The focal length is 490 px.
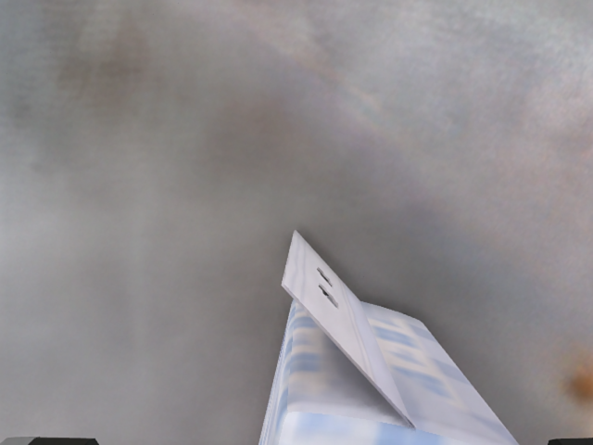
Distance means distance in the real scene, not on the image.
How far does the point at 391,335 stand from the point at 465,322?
0.283 feet

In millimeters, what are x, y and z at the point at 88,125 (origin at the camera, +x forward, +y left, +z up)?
(306, 131, 61)

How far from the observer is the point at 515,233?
1.008 feet

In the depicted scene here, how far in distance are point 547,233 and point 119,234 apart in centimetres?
27.2

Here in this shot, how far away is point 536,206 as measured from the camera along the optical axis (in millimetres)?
305

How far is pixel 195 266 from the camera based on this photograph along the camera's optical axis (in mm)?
313

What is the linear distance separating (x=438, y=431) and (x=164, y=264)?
0.207 meters

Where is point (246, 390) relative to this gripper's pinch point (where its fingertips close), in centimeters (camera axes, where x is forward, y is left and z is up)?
(23.4, 3.8, -6.6)

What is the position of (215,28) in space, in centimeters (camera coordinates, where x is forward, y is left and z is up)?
(29.9, 5.0, 11.9)

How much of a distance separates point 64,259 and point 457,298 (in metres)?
0.254

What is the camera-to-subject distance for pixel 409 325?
0.283 m

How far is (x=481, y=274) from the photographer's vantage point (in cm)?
31.0

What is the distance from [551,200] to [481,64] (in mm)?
96

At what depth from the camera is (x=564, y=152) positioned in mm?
302

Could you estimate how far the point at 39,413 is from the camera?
0.325 metres

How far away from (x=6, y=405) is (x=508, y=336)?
334mm

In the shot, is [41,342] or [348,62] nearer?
[348,62]

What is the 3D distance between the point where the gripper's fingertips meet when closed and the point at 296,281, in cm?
9.2

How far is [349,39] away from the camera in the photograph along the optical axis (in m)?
0.298

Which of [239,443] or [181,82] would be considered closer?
[181,82]

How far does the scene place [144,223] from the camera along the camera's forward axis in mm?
312

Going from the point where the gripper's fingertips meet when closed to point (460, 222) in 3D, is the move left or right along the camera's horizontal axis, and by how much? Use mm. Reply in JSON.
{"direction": "right", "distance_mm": 100}

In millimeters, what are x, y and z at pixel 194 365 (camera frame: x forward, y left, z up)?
(320, 67, -94)

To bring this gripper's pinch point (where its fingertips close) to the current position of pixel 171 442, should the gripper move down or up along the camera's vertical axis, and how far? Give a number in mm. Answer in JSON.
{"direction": "down", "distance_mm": 103}
